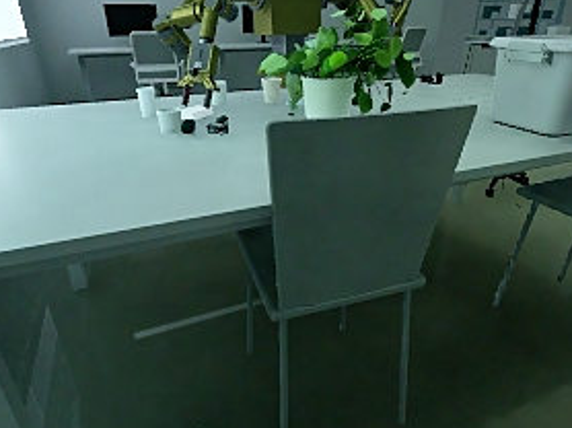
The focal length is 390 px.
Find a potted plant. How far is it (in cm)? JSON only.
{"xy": [328, 83], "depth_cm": 112.3}
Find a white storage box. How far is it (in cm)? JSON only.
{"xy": [550, 108], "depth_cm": 100.1}
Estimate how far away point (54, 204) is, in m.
0.68
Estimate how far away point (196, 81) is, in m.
1.26
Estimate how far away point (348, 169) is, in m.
0.68
